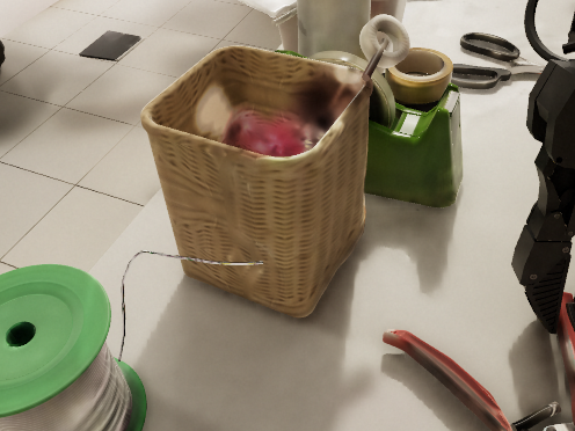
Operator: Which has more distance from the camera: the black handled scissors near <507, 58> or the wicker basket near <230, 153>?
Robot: the black handled scissors
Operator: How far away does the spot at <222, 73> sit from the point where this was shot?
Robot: 43.3cm
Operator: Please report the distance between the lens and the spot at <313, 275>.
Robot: 39.8cm
